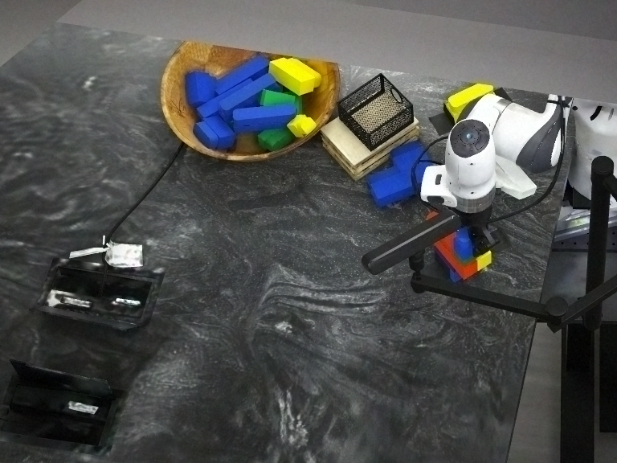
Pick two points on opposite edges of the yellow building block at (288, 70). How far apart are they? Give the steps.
True size ≈ 10.2 cm
Opposite edges: (273, 60), (314, 87)
Size in pixels = √((314 - 273)² + (87 - 60)²) = 49 px
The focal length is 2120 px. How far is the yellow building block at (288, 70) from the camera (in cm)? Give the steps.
Distance from the camera = focal length · true size / size in pixels = 2120 · 10.2 / 49 = 441.3 cm
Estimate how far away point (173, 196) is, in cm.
417.5
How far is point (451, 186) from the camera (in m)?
3.703
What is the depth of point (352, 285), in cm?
403.8
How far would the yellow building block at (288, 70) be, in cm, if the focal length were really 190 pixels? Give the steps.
Distance from the camera = focal length · true size / size in pixels = 190 · 10.2 / 49 = 39.6 cm
